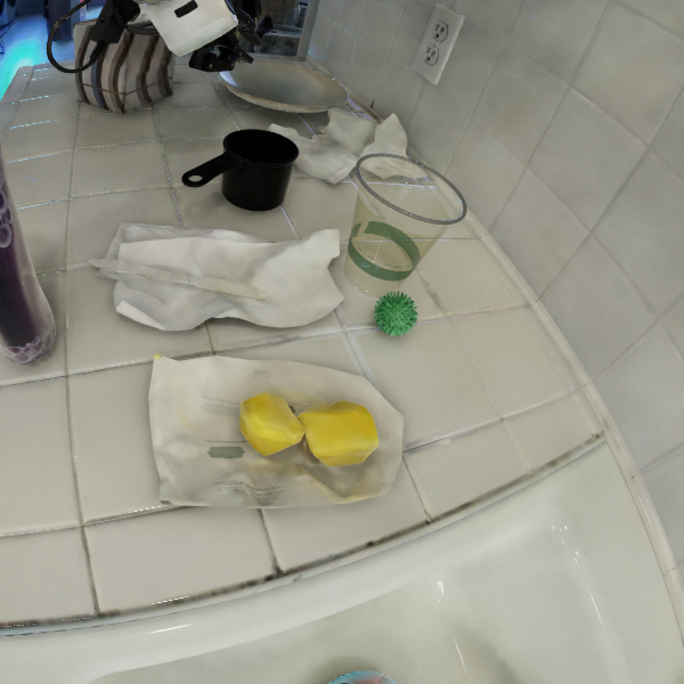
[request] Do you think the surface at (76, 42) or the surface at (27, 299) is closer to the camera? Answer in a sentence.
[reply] Looking at the surface at (76, 42) and the surface at (27, 299), the camera sits closer to the surface at (27, 299).
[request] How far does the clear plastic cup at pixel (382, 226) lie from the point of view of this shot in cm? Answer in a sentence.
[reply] From where the picture was taken, the clear plastic cup at pixel (382, 226) is about 31.9 centimeters away.
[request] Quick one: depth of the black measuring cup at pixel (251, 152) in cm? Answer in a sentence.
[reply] The z-distance from the camera to the black measuring cup at pixel (251, 152) is 43.3 centimeters.
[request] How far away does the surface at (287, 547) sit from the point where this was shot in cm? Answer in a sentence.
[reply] The surface at (287, 547) is at a depth of 24.2 centimeters.
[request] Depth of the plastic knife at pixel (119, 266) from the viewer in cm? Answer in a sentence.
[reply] The plastic knife at pixel (119, 266) has a depth from the camera of 32.6 centimeters.
